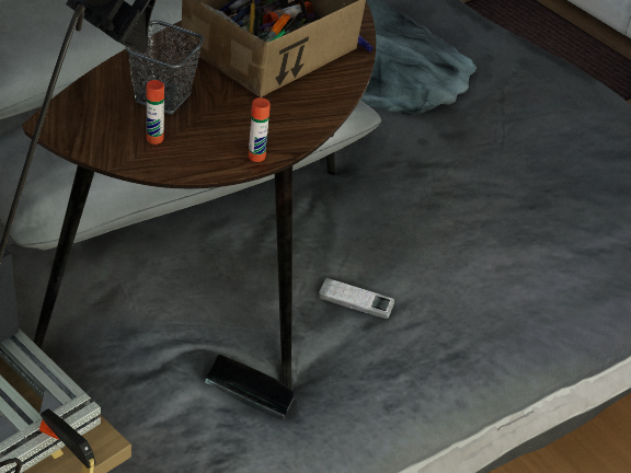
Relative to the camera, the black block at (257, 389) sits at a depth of 7.0 feet.
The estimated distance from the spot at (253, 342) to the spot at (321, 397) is 0.5 feet.
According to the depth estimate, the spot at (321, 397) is 7.2 feet from the camera.
